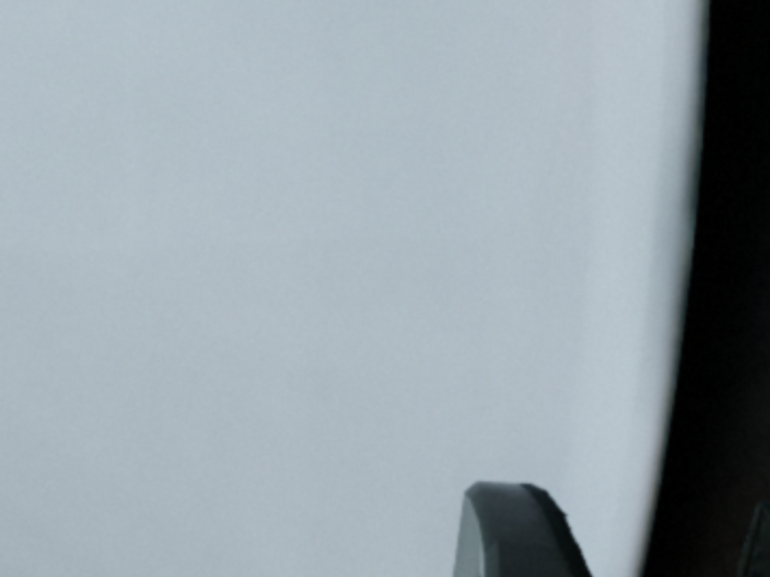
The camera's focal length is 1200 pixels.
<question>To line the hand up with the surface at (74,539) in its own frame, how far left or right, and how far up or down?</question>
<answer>69 mm left; 67 mm down</answer>
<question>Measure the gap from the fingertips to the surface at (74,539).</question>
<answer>Roughly 137 mm</answer>
